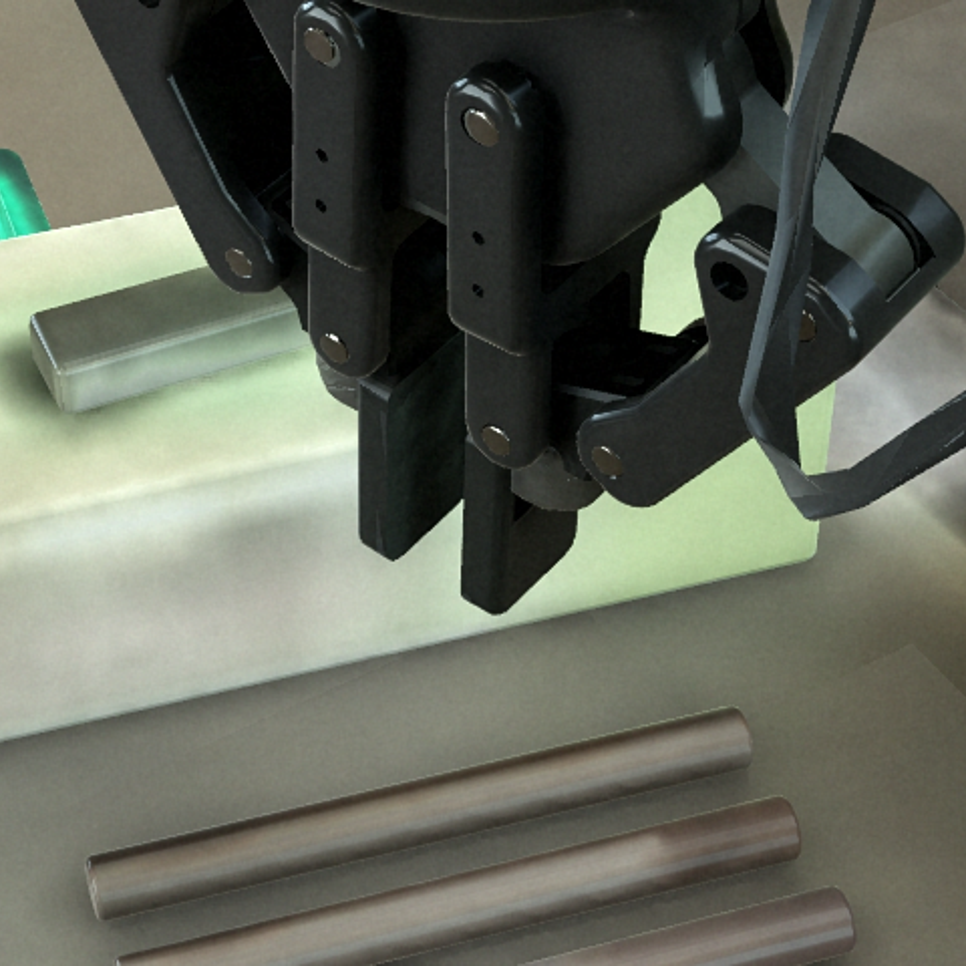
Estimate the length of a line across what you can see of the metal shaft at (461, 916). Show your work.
Physical size ≈ 1.2 cm
Edge pixels: (451, 873), (467, 941)
Size in the image = sqrt((467 - 451)^2 + (941 - 873)^2) = 70 px
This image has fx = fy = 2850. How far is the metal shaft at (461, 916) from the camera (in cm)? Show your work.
Depth = focal length * physical size / size in the image = 2850 * 1.2 / 70 = 48.9 cm
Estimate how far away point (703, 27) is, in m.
0.335
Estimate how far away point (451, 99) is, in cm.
35.6
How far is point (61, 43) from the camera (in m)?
1.979
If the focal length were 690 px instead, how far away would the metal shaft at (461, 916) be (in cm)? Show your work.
Depth = focal length * physical size / size in the image = 690 * 1.2 / 70 = 11.8 cm
